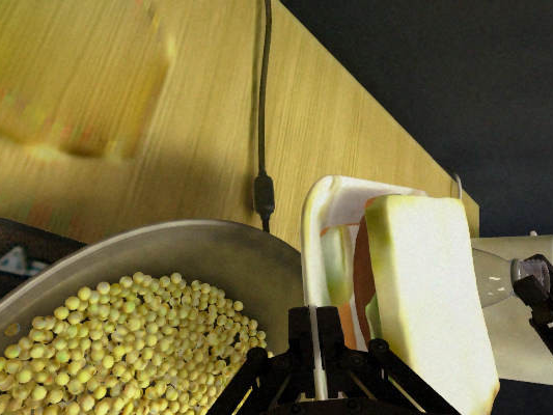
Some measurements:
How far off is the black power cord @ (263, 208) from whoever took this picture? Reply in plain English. Roughly 39.4 cm.
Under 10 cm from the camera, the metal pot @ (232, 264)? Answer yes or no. no
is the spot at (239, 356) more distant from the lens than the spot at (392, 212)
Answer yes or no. yes
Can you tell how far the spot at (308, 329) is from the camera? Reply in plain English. Somewhere near 15.5 cm.
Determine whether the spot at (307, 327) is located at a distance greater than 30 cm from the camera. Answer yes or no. no
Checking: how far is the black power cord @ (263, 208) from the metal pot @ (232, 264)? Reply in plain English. Just about 13.3 cm.
